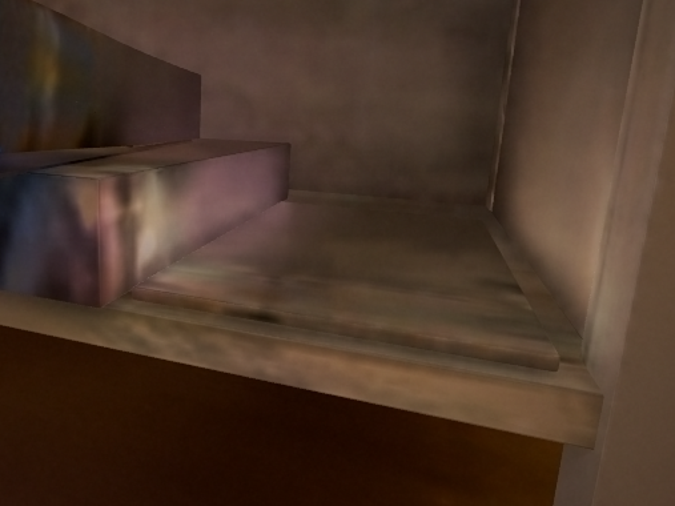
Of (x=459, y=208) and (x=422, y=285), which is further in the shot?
(x=459, y=208)

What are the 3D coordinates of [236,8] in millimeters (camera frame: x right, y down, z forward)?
(-92, -220, 450)

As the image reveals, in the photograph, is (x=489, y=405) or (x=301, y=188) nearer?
(x=489, y=405)

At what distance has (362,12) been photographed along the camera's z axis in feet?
1.44

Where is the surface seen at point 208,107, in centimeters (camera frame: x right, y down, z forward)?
(-12.4, -13.8, 47.5)

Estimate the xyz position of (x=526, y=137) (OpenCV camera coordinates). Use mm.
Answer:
(103, -67, 327)

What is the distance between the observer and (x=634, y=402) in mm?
148

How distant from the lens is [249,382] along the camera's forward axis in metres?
0.42

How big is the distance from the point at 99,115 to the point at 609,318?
0.18 metres

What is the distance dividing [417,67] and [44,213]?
1.162ft

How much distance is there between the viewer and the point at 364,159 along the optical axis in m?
0.47

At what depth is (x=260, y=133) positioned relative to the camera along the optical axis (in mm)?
475

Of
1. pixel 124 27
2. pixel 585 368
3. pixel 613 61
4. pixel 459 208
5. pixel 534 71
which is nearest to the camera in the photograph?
pixel 585 368

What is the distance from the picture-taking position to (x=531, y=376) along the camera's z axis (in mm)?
160

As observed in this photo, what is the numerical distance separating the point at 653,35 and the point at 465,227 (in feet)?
0.64

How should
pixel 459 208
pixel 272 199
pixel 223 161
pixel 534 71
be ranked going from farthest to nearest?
1. pixel 459 208
2. pixel 272 199
3. pixel 534 71
4. pixel 223 161

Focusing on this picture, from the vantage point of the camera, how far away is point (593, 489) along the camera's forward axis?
0.514 ft

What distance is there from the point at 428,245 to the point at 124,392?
252 mm

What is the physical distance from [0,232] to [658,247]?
19.1 cm

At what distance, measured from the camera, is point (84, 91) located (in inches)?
6.85

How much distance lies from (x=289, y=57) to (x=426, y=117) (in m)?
0.13

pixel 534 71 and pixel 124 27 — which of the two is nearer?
pixel 534 71

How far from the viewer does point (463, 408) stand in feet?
0.53
